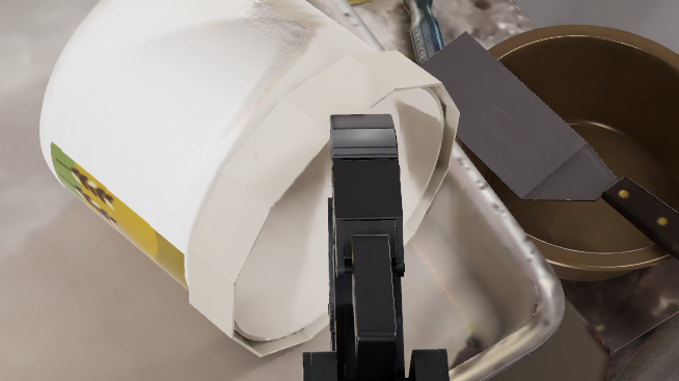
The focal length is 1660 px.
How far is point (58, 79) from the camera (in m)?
0.78
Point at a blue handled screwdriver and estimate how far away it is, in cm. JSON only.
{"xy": [427, 38], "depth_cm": 112.1}
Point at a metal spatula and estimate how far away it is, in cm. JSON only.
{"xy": [552, 146], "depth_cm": 102.9}
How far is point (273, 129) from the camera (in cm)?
72.7
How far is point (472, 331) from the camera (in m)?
0.85
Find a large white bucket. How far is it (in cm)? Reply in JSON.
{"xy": [241, 175], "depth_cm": 72.3}
